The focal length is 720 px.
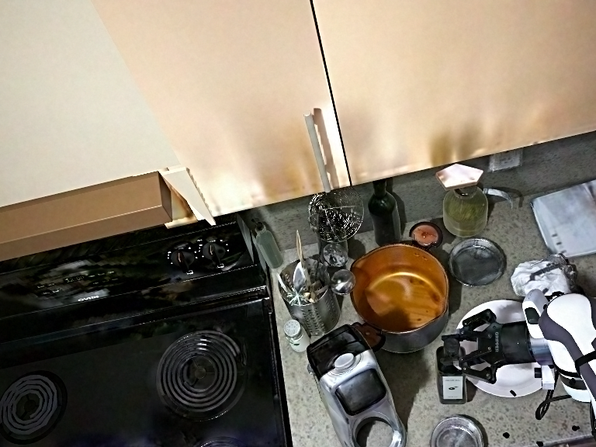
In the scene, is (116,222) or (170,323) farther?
(170,323)

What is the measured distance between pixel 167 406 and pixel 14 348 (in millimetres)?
457

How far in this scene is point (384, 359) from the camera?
169.4 centimetres

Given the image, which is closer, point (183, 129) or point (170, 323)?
point (183, 129)

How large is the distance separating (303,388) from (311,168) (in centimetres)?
69.4

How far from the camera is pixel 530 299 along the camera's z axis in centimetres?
123.2

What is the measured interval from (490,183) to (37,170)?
1104 millimetres

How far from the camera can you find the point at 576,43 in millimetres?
1033

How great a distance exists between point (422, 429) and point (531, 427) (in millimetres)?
231

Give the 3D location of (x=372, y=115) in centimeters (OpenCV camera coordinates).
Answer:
(11.3, -16.5, 109.9)

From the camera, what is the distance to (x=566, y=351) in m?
1.10

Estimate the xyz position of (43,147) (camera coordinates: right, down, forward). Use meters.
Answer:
(-0.370, -0.111, 1.052)

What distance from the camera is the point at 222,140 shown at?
109.8cm

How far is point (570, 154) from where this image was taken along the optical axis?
5.656 ft

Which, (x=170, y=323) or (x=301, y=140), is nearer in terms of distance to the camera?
(x=301, y=140)

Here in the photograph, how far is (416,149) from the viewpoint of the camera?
1.19 metres

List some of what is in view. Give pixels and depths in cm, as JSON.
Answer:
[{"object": "shallow metal dish", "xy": [486, 258], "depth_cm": 177.7}, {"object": "dark bottle", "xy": [385, 215], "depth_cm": 169.6}, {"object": "cooking pot", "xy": [416, 291], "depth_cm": 176.4}, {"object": "translucent bottle", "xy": [268, 253], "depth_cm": 179.8}, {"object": "metal ladle", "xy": [339, 284], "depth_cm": 158.9}, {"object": "glass oil jug", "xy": [466, 218], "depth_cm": 173.9}]

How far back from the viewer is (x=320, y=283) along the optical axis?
1.63m
